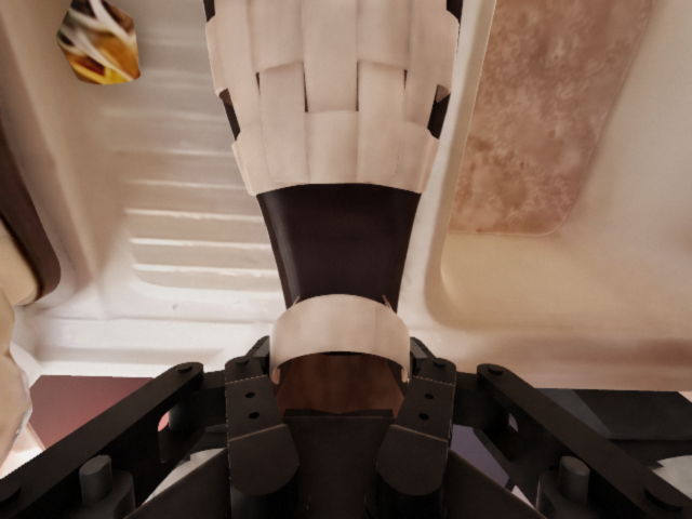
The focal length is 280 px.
real distance the surface at (359, 168) to the surface at (231, 396) = 7 cm.
the surface at (358, 254) distance to camera = 15 cm.
depth reading for the surface at (359, 168) = 8 cm.
line length the surface at (567, 438) to the surface at (334, 427) = 6 cm.
